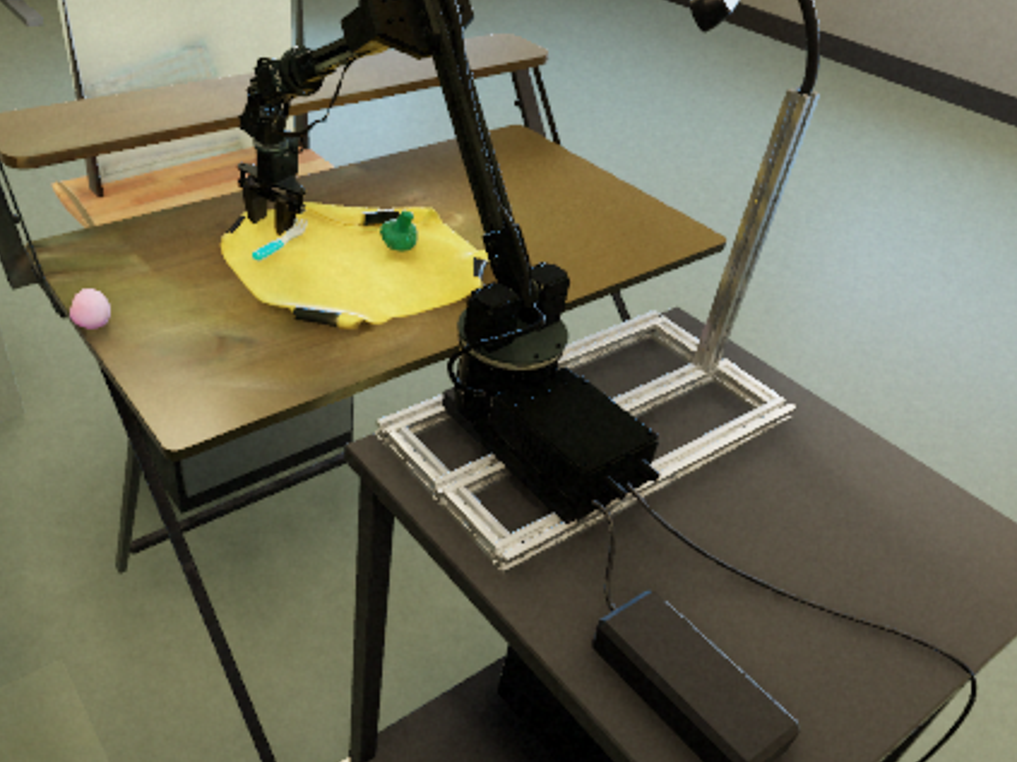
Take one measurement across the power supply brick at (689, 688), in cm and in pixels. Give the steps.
True size: about 6.6 cm
Edge pixels: (660, 718), (724, 653)
Size in pixels = sqrt((724 - 660)^2 + (718 - 653)^2) = 91 px
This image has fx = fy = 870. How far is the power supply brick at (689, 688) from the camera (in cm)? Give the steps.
Depth = focal length * true size / size in pixels = 870 * 6.6 / 91 = 63.1 cm
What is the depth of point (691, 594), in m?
0.710
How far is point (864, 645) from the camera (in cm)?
68.1
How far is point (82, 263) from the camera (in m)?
1.041
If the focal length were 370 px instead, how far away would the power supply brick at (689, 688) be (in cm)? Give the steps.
Depth = focal length * true size / size in pixels = 370 * 6.6 / 91 = 26.8 cm
